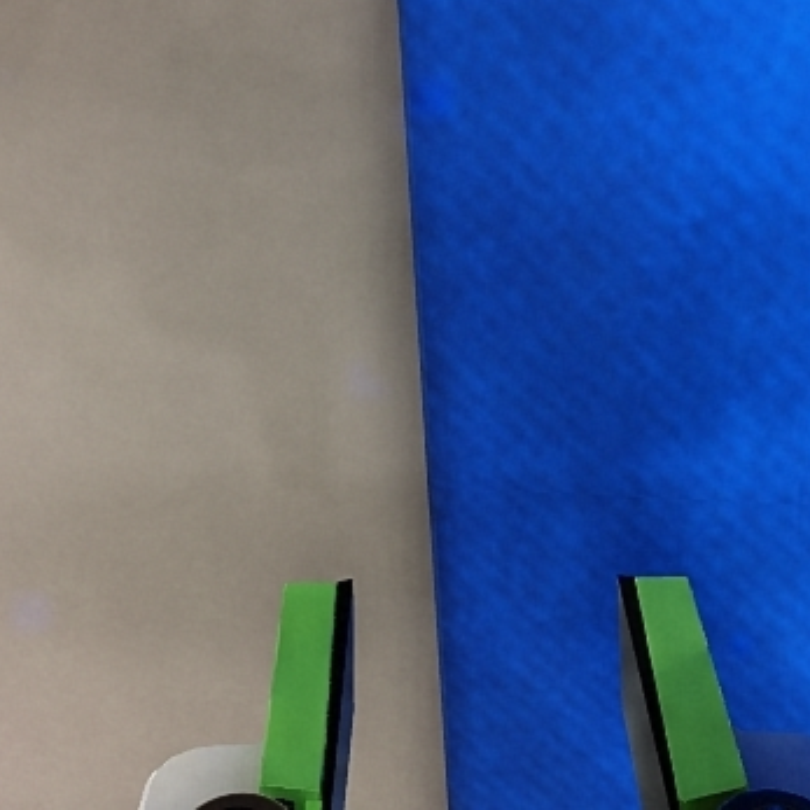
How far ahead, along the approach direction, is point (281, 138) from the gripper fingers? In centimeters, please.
I'd say 2.7 centimeters.
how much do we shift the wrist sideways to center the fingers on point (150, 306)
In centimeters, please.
Approximately 4.6 centimeters left.
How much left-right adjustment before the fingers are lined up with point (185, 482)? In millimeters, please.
Around 43 millimeters left.
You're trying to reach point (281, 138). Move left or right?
My answer: left.
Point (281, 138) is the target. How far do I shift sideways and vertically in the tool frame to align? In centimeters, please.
Move the gripper 2.7 centimeters left and 5.8 centimeters up.
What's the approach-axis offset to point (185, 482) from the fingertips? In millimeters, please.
30 millimeters along the approach axis.
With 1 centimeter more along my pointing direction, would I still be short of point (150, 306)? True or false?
true
